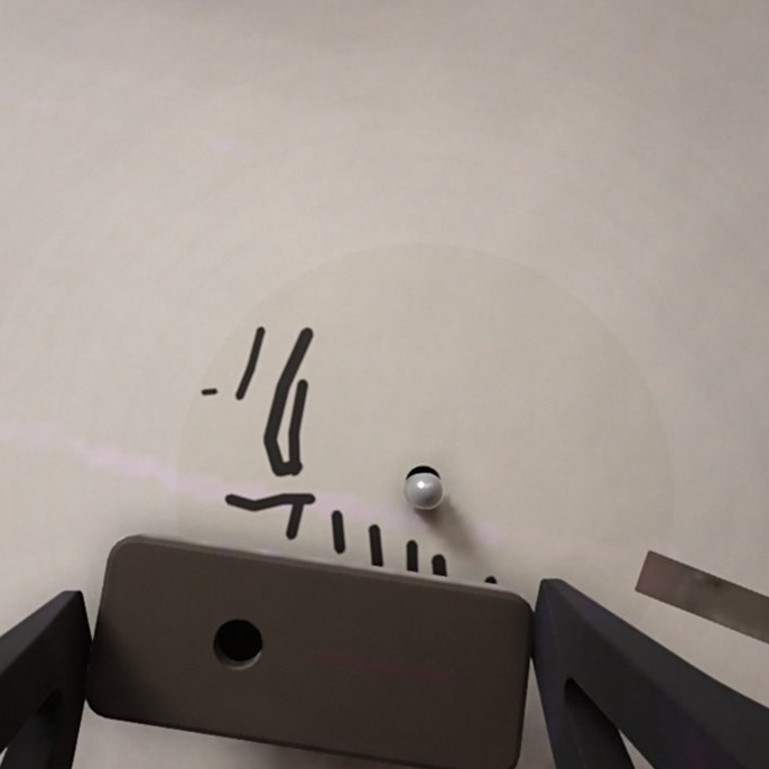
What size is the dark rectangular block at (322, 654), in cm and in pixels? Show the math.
Real size ≈ 6.8 cm
Opposite edges: (96, 619), (527, 687)
Size in pixels = √((527 - 96)² + (687 - 619)²) = 436 px
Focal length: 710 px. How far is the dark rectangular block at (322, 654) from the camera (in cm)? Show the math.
Distance from the camera = focal length · real size / size in pixels = 710 · 6.8 / 436 = 11.1 cm
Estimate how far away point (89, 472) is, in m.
0.141
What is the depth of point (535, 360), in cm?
14.3
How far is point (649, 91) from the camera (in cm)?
14.8
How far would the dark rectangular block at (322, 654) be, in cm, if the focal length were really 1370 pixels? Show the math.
Distance from the camera = focal length · real size / size in pixels = 1370 · 6.8 / 436 = 21.4 cm
